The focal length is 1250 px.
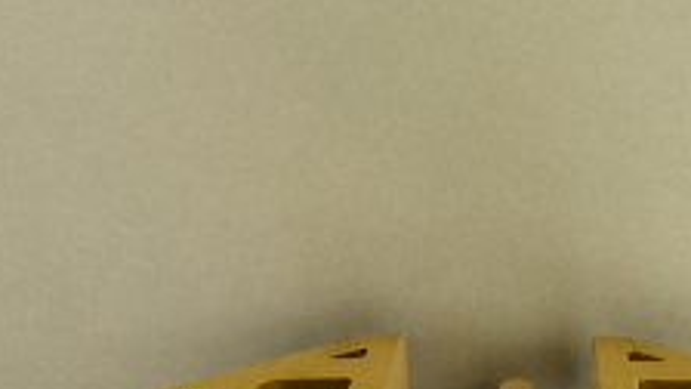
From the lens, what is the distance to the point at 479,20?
0.149 meters

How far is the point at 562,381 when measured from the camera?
0.568ft

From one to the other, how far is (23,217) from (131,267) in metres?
0.015

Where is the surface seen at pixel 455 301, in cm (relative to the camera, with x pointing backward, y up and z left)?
(-16.9, -1.4, -1.5)

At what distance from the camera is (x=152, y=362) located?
0.594ft

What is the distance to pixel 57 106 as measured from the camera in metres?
0.163

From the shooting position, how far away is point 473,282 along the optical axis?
0.549 ft

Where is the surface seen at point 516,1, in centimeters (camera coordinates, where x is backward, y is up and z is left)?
(-14.7, 2.3, -2.0)

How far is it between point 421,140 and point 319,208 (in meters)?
0.017

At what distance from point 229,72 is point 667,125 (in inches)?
2.16

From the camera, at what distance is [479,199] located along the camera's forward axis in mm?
161

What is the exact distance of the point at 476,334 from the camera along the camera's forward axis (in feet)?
0.562

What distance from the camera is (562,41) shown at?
149 millimetres

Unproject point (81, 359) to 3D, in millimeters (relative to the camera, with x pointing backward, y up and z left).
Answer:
(-182, -23, 36)

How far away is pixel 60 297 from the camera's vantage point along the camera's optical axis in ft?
0.583
